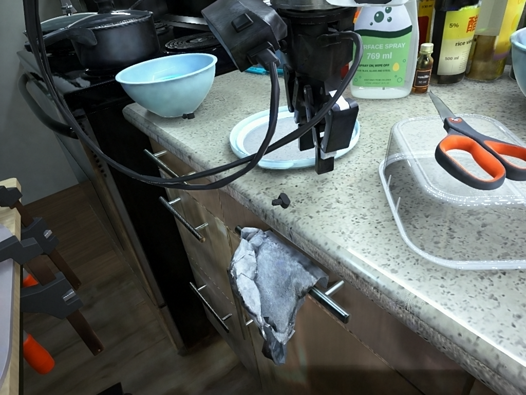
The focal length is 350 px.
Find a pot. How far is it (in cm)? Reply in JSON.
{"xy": [88, 46], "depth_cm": 74.5}
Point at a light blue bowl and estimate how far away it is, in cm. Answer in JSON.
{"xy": [162, 93], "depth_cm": 58.2}
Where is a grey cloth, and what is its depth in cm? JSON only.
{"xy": [255, 274], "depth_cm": 43.5}
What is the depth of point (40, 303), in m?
0.470
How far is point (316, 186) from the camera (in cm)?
41.1
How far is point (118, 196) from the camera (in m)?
0.820
